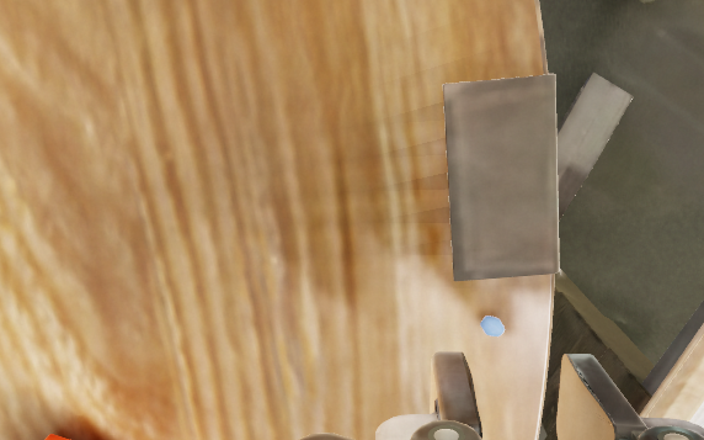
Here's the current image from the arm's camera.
Operator: Does pixel [620, 234] or pixel [411, 36] sit farther from the camera?
Robot: pixel [620, 234]
Operator: Compute the norm of the vector from pixel [192, 37] to pixel [411, 36]. In cm, please. Just the number.
Robot: 5.4
Operator: depth from camera for pixel [3, 89]
In cm, please. Just the number.
Robot: 18.9
